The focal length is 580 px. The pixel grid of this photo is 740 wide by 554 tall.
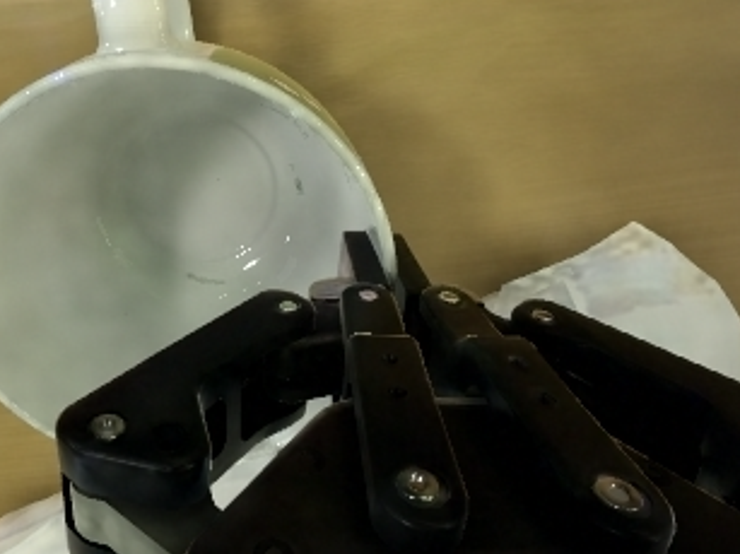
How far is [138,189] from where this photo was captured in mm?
210

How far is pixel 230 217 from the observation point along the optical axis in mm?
222

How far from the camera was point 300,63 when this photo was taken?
206 mm

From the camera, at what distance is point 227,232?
22.5cm

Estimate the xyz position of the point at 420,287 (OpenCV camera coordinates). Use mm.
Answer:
(10, 2, 143)

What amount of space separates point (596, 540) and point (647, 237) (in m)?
0.177

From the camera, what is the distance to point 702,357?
25.5cm

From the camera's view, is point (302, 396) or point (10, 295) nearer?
point (302, 396)

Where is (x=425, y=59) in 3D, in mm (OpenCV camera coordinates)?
(18, -79, 214)

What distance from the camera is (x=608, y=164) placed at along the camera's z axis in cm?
24.6

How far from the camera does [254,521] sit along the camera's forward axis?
0.076 metres

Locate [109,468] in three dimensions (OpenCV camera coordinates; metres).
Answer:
(-0.037, 0.027, 0.078)

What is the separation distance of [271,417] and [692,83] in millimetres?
203

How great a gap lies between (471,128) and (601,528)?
0.173 m

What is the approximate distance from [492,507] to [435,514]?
0.014 metres

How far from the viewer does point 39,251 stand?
0.182 m

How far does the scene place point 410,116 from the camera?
0.730 feet

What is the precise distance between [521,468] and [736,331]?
19.4 centimetres

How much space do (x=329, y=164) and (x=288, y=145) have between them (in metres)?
0.020
